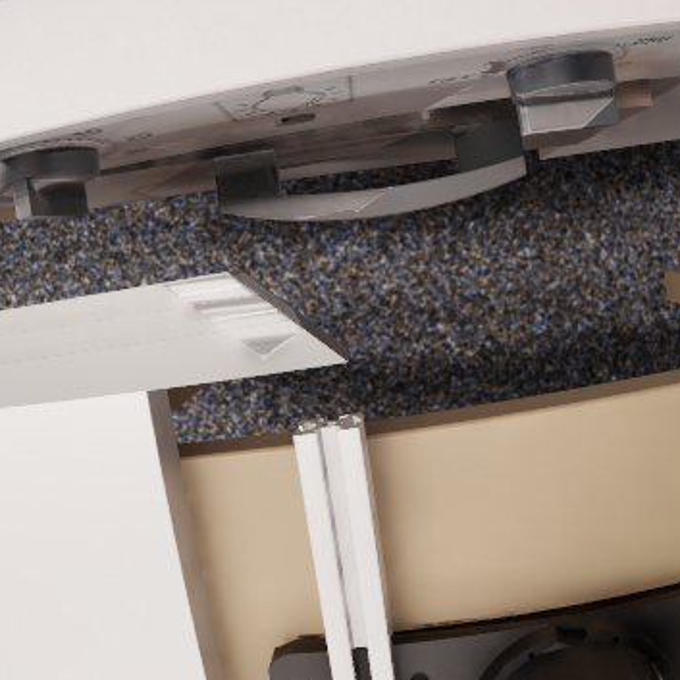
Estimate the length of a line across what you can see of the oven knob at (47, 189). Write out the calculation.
Actual size ≈ 2.4 cm
Endpoints: (47, 144), (47, 219)
Size in the image = 219 − 144 = 75 px
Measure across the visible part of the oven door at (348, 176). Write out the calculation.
Actual size ≈ 3.7 cm
Endpoints: (340, 125), (356, 219)
Size in the image = √((356 − 340)² + (219 − 125)²) = 95 px
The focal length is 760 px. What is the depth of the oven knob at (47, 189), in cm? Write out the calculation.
Distance = focal length × actual size / size in the image = 760 × 2.4 / 75 = 24.3 cm
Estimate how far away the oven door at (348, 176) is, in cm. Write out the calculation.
Distance = focal length × actual size / size in the image = 760 × 3.7 / 95 = 29.6 cm
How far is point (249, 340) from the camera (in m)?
0.221
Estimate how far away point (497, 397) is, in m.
0.705
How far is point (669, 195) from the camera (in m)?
0.672
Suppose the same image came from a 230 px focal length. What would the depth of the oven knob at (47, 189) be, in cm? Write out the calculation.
Distance = focal length × actual size / size in the image = 230 × 2.4 / 75 = 7.4 cm
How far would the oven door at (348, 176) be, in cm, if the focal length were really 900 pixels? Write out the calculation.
Distance = focal length × actual size / size in the image = 900 × 3.7 / 95 = 35.1 cm
